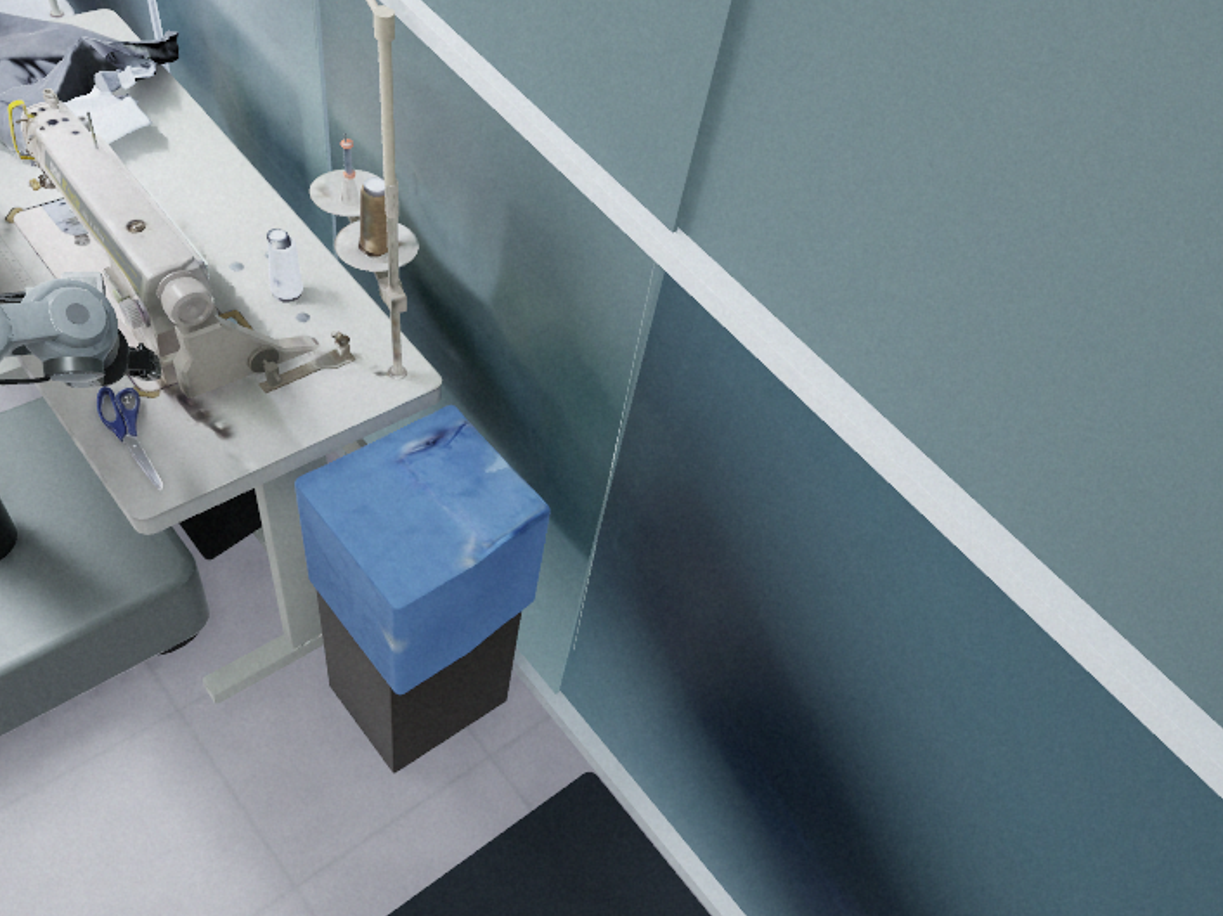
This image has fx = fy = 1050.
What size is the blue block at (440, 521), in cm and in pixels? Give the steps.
True span ≈ 40.4 cm
Opposite edges: (329, 605), (512, 468)
Span in the image = √((512 − 329)² + (605 − 468)²) = 229 px
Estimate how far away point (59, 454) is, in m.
2.112
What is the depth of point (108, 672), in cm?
205.5
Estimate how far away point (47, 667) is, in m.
1.920
